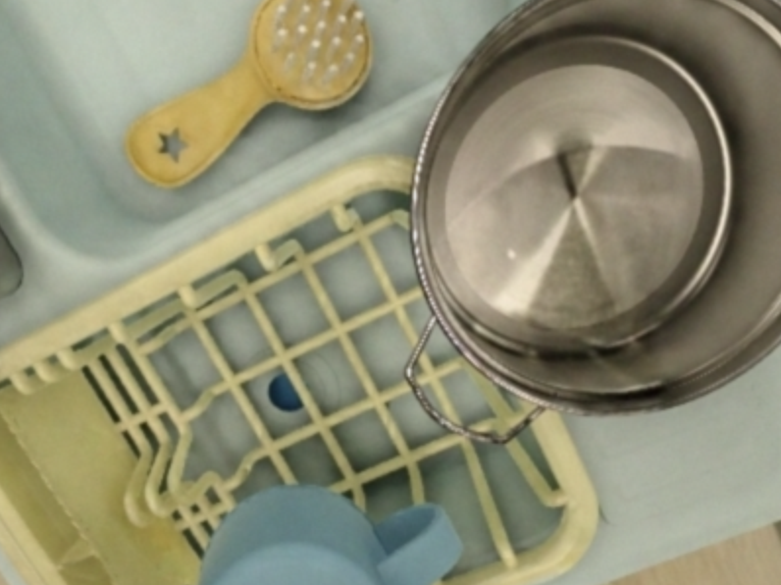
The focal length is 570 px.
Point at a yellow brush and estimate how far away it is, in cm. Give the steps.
Pixel: (303, 65)
Endpoints: (123, 140), (364, 16)
Span in the image = sqrt((364 - 123)^2 + (140 - 16)^2) = 271 px
True span: about 9.6 cm
Distance = focal length * true span / span in the image = 570 * 9.6 / 271 = 20.2 cm
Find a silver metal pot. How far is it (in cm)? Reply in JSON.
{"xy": [677, 89], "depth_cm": 14.8}
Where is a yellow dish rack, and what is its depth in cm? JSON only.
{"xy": [22, 485], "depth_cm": 19.8}
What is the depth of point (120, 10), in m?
0.210
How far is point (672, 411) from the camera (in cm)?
17.0
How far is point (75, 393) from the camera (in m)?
0.216
